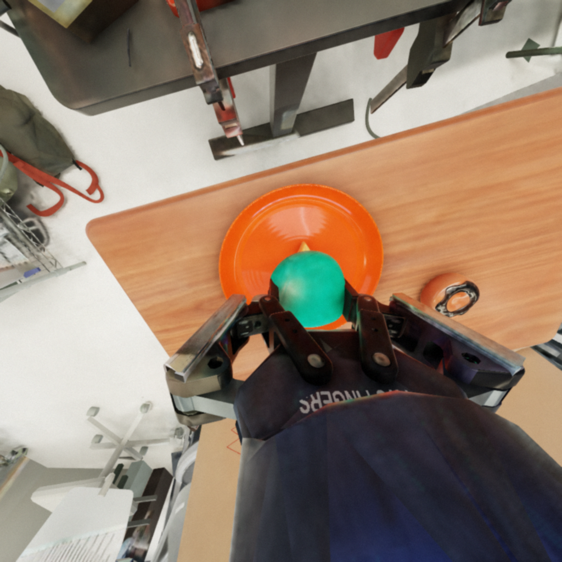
Question: Is it the green ball toy at <309, 298> or the rucksack at <39, 154> that's closer to the camera?
Answer: The green ball toy.

Question: Is it the point at <291, 96> or the point at <448, 192> that's closer to the camera?
Answer: The point at <448, 192>.

Question: Is it the point at <373, 406> or the point at <228, 246> that's closer to the camera?
Answer: The point at <373, 406>.

Question: Is it the point at <208, 423> or the point at <254, 247> that's closer to the camera?
Answer: The point at <254, 247>.

Question: For this image, determine the depth of the point at <355, 560>.
Answer: 0.023m.

Question: Find the distance between the rucksack at <39, 154> and the green ball toy at <309, 298>.
Answer: 1.221m.

